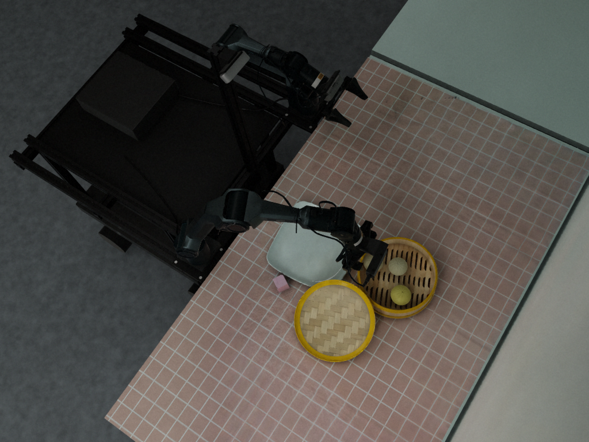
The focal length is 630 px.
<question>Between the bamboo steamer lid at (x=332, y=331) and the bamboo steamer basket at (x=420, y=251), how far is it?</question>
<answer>0.34 m</answer>
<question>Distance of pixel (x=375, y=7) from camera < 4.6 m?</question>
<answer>yes</answer>
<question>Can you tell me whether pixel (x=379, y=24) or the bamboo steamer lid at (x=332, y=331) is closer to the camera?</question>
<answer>the bamboo steamer lid at (x=332, y=331)</answer>
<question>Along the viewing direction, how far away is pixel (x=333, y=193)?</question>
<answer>1.92 m</answer>
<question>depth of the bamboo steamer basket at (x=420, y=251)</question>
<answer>1.79 m</answer>
